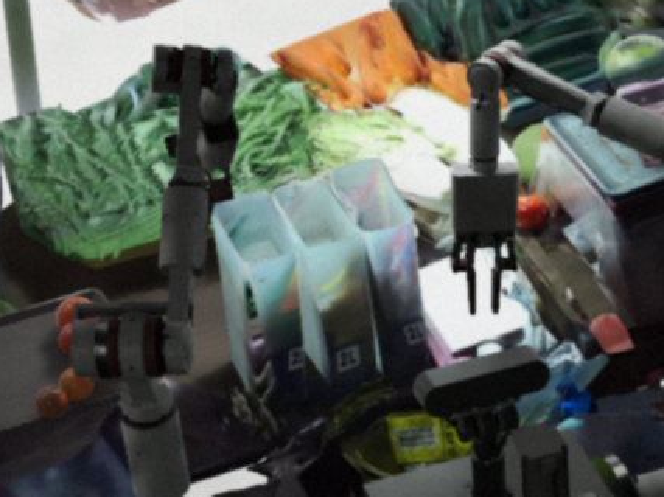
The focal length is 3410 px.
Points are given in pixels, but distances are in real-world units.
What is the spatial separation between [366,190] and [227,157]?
494mm

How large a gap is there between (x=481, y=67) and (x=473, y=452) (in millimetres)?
576

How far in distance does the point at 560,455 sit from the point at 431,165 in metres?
1.028

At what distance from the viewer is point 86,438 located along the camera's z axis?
4234mm

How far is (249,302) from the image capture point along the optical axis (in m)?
4.444

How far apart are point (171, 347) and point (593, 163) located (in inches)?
34.98

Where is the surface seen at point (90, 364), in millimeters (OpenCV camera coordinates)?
(-271, 130, 3842)

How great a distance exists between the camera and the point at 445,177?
4716mm

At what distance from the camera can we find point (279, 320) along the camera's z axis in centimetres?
447.4

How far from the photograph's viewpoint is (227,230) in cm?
454.9

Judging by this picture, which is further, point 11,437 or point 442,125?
point 442,125

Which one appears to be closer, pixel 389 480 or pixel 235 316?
pixel 389 480

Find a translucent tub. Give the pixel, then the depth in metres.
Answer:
(408,348), 4.569 metres

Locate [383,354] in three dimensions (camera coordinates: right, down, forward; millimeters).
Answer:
(69, 142, 4560)

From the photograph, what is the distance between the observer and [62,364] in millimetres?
4246

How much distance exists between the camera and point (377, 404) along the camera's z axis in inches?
178.80

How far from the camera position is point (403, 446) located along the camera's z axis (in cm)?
453.2

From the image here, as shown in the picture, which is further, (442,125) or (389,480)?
(442,125)
